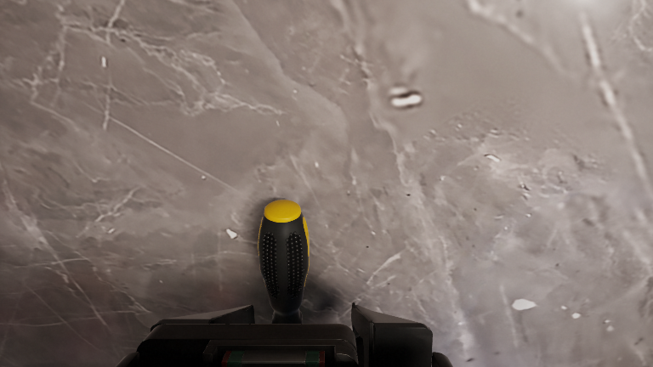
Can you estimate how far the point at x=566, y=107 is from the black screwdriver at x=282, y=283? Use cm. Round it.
Roughly 16 cm.
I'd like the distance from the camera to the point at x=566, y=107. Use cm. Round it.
About 18 cm from the camera.
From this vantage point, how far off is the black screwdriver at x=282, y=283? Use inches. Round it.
Approximately 8 in.
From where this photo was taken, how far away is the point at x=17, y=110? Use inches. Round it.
7 in or so.
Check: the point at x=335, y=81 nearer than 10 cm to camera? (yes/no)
no
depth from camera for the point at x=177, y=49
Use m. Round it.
I'd say 0.17 m.
